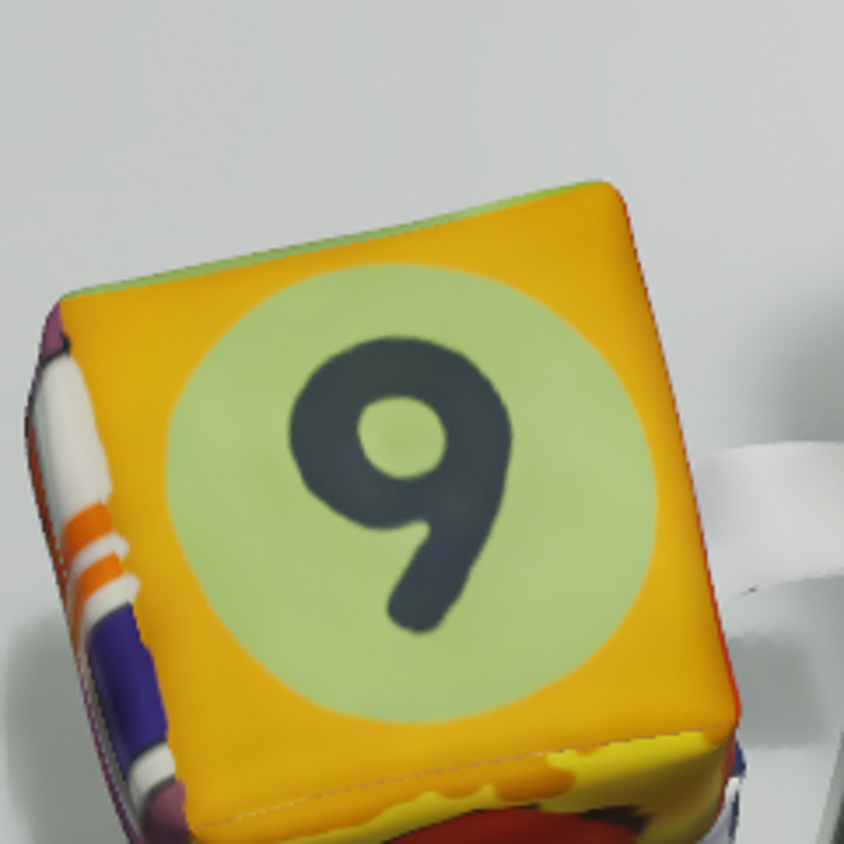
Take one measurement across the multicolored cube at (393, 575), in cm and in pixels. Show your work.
Actual size: about 8.4 cm
Opposite edges: (74, 654), (696, 501)
Size in pixels = sqrt((696 - 74)^2 + (654 - 501)^2) = 641 px
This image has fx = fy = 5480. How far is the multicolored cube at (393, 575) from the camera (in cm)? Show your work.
Depth = focal length * actual size / size in pixels = 5480 * 8.4 / 641 = 71.8 cm
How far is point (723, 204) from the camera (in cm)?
98.2
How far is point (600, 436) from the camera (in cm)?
71.6
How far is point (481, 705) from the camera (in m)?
0.70
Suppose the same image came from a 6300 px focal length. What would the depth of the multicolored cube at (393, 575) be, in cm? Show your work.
Depth = focal length * actual size / size in pixels = 6300 * 8.4 / 641 = 82.6 cm
